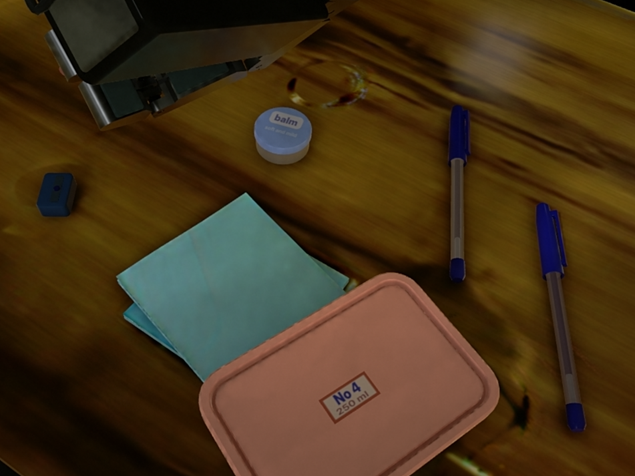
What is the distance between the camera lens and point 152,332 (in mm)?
329

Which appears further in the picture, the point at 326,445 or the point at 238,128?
the point at 238,128

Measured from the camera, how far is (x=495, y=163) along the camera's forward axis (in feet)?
1.380

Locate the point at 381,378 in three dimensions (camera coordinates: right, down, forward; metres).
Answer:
(0.026, 0.058, 0.251)

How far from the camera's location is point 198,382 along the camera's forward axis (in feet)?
1.050

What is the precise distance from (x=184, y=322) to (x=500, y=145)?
25.3 cm

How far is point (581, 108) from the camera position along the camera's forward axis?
45.8 centimetres

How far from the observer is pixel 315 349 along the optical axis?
25.6cm

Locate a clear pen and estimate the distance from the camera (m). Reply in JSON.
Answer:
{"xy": [576, 412], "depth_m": 0.315}

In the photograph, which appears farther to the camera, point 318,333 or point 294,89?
point 294,89

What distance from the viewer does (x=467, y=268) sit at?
0.372 metres

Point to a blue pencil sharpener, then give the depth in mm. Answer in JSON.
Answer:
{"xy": [51, 199], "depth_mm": 364}

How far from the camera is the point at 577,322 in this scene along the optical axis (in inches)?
14.01

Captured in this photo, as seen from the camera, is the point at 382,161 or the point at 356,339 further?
the point at 382,161

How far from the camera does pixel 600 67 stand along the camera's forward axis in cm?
48.6

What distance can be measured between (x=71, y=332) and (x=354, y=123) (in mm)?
233

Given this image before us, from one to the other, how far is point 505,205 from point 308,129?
139 millimetres

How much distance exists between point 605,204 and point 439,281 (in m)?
0.135

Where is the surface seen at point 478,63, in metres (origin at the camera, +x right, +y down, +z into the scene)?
(0.126, -0.137, 0.479)
